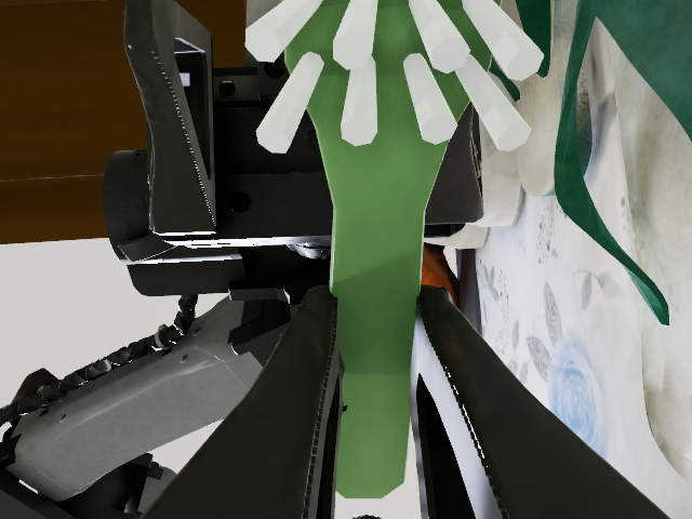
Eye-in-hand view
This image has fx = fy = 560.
Compute the norm of the vector from the spot at (373,491) to the spot at (127,168). (Unit: millimeters) Leave out the unit.
199
Please give distance of the spot at (338,202) from the spot at (418,210). (Unit: millimeters) Leave out the unit.
11
depth check: the spot at (338,202) beyond the spot at (127,168)?
No
Guess how far the spot at (418,210) is from the lens. (Unit: millimeters) Leave out the unit.
78
The spot at (334,218) and the spot at (373,491): which of them is farther from the lens?
spot at (373,491)
